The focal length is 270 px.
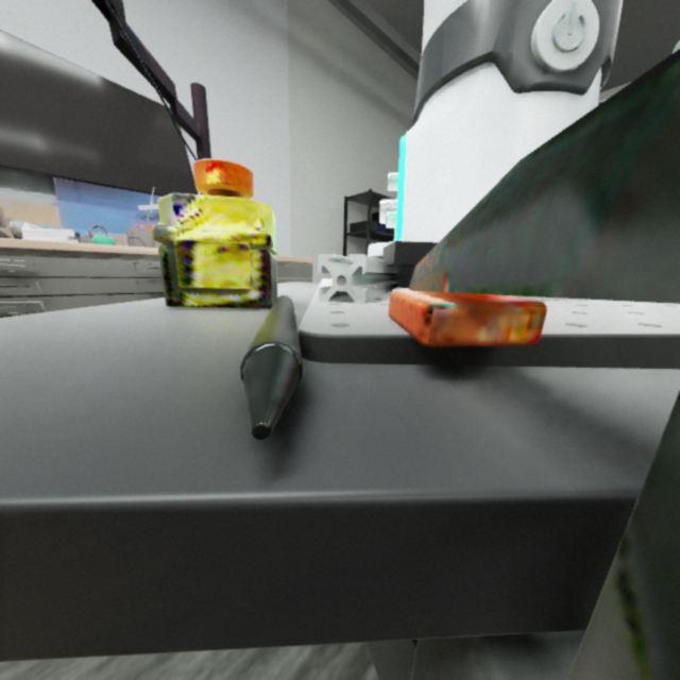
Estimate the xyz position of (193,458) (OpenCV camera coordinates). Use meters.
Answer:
(-0.018, 0.015, 0.034)

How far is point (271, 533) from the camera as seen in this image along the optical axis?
0.029 meters

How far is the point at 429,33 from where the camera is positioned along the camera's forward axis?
0.185 m

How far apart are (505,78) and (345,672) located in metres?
0.964

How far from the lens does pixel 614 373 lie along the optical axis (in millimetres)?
73

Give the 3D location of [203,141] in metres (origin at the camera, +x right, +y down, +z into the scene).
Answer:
(-0.345, -0.500, 0.681)

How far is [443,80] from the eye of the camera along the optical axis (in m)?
0.173

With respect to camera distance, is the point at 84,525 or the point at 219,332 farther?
the point at 219,332

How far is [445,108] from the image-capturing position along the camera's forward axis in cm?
17.4

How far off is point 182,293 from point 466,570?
0.192 metres

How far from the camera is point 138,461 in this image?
0.107 feet

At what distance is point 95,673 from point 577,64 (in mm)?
1142

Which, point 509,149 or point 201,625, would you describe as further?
point 509,149

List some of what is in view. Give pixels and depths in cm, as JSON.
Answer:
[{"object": "pen", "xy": [277, 343], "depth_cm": 4.7}]

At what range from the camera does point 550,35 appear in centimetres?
14.1

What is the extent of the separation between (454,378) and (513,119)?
0.586 ft

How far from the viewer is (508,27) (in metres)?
0.146

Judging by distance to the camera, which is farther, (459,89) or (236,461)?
(459,89)
